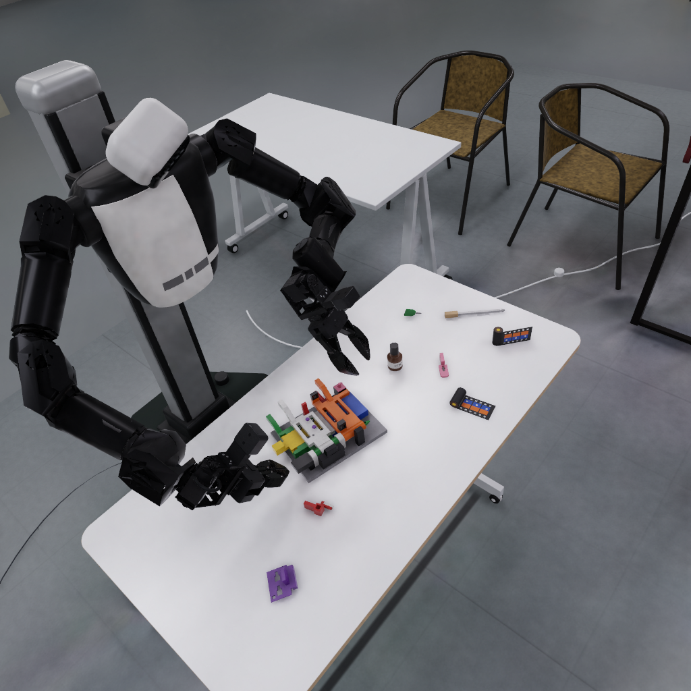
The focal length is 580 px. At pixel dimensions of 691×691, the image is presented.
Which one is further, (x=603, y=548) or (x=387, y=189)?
(x=387, y=189)

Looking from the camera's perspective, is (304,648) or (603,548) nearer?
(304,648)

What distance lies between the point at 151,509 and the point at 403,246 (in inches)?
64.55

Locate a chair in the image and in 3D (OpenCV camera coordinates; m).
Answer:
[594, 173], at (1.193, -0.822, 2.786)

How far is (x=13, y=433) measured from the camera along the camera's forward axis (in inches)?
99.98

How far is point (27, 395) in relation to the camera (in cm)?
99.5

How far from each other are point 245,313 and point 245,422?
1.578 m

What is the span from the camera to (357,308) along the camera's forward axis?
5.644 ft

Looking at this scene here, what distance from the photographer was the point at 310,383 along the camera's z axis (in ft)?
4.996

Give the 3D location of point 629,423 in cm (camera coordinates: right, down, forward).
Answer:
(110.8, 30.4, 226.9)

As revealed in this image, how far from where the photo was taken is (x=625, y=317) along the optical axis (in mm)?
2685

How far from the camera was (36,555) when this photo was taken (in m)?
2.109

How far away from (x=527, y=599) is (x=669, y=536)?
53.8 centimetres

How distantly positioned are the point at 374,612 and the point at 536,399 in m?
0.918

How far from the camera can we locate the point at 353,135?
265.8cm

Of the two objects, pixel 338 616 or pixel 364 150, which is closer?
pixel 338 616

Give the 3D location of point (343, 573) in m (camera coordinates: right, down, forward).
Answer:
(-0.003, 0.452, 1.152)

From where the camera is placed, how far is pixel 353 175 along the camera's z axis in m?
2.394
